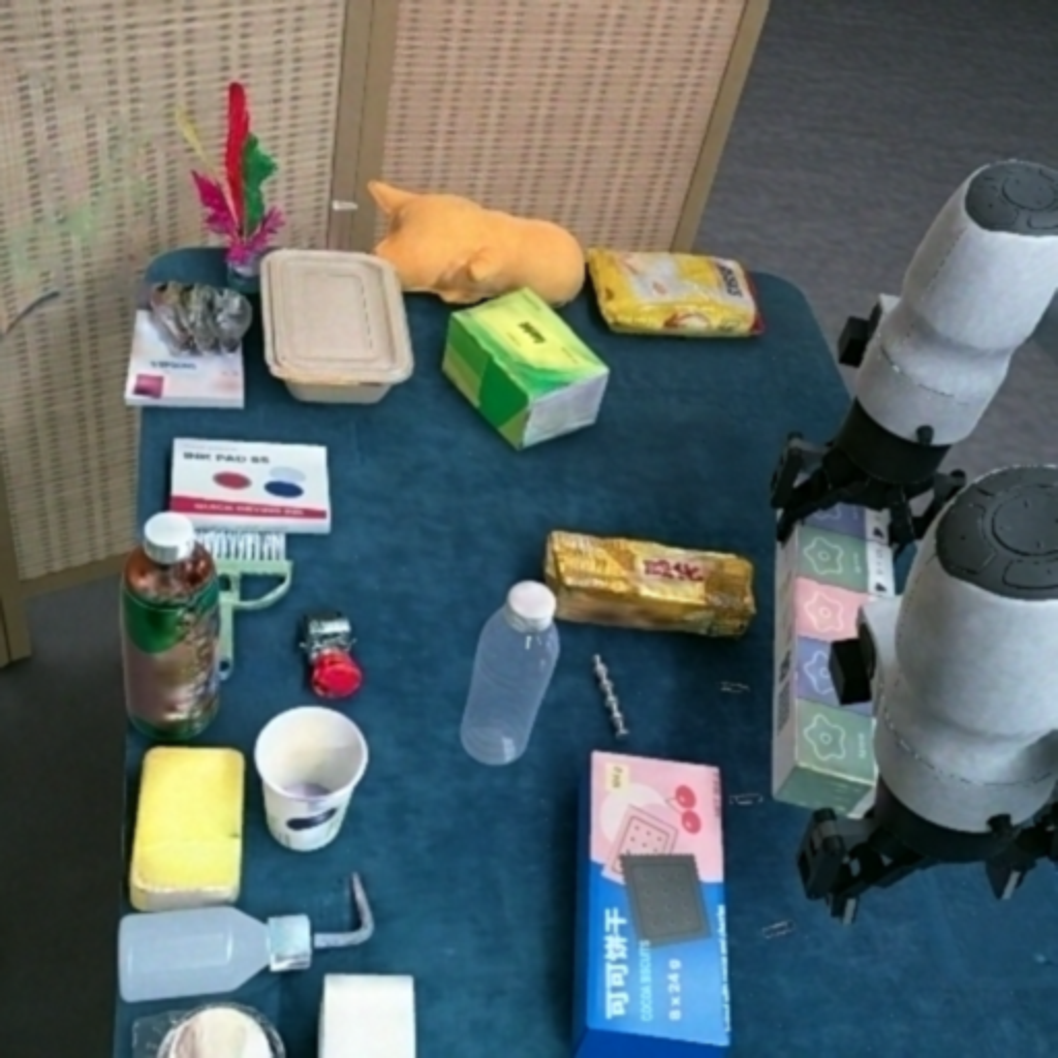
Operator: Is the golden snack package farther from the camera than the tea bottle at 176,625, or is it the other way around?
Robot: the golden snack package
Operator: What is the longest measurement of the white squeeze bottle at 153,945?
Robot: 11.8 centimeters
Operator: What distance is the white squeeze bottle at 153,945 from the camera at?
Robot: 84.3 centimeters
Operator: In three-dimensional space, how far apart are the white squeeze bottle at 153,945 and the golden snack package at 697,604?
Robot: 50.3 centimeters
